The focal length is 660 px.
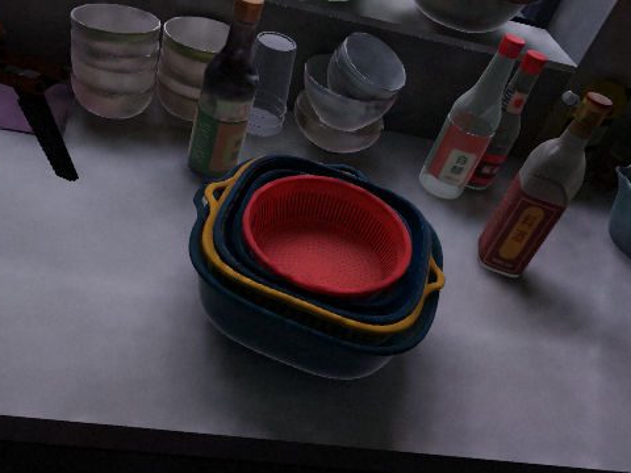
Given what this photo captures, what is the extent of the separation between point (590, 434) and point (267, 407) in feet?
1.165

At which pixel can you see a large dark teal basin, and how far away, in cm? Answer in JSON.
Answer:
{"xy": [322, 354], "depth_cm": 59.8}

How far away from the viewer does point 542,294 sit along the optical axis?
87.9 cm

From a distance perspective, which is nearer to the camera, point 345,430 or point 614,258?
point 345,430

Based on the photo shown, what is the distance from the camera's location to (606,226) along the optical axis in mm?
1068

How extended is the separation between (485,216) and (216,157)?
0.417 metres

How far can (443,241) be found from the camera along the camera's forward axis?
2.975ft

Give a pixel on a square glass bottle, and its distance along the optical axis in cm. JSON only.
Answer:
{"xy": [527, 212], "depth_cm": 81.8}

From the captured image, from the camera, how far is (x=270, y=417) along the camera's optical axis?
60.9cm

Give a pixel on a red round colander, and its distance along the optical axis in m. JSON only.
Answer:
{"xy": [295, 212], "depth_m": 0.731}

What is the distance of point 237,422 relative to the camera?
59.4 centimetres

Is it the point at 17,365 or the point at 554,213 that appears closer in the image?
the point at 17,365

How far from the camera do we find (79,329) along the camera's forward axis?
0.618 meters

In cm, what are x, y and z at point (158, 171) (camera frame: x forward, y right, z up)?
(83.8, -20.3, 8.4)

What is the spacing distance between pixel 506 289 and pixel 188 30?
0.565m

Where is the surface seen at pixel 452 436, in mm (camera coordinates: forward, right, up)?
(657, 135, -198)

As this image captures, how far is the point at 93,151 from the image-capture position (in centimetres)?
83.0

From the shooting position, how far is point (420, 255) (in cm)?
68.4

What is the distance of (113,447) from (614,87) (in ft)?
2.986

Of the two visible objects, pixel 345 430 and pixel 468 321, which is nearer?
pixel 345 430

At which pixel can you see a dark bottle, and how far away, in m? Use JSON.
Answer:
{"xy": [229, 112], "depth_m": 0.782}
